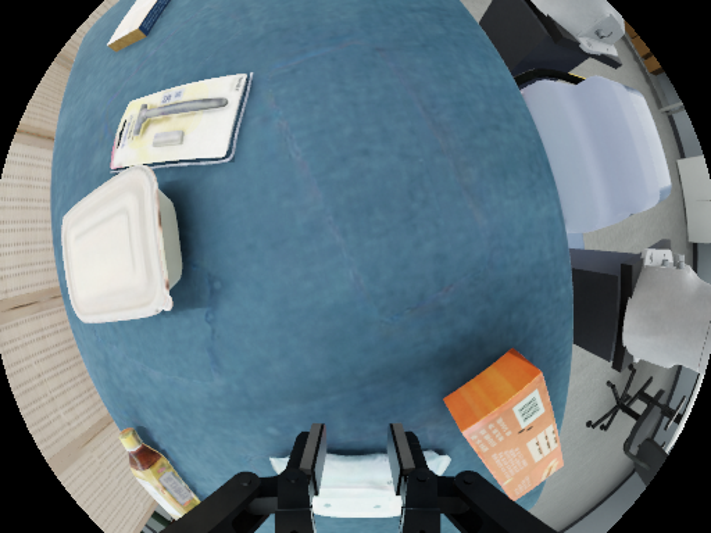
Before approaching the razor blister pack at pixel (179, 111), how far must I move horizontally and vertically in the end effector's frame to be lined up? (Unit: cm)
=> 17.6 to the left, 24.5 up
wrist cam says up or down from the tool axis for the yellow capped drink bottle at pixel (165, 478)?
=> down
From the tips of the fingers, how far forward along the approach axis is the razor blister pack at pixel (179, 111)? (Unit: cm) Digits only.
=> 7.6
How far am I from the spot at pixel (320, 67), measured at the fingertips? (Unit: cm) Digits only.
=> 29.5
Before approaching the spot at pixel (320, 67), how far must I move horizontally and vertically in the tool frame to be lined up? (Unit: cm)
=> 3.4 to the left, 27.9 up
